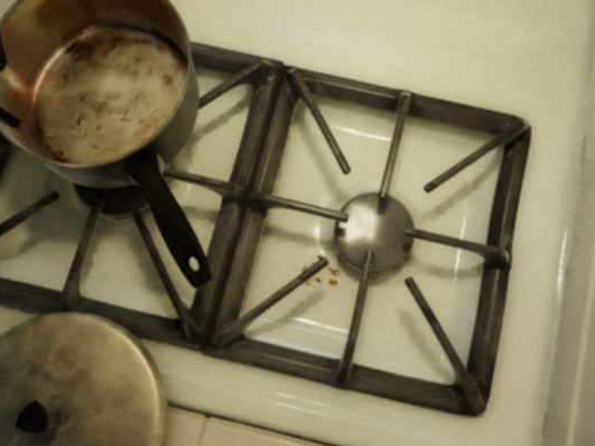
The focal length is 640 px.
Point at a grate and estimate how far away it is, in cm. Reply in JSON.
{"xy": [475, 393], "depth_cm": 48.9}
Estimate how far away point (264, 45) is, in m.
0.593
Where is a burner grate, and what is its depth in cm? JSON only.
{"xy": [199, 319], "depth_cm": 52.0}
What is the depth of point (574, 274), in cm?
40.8
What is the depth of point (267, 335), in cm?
53.2
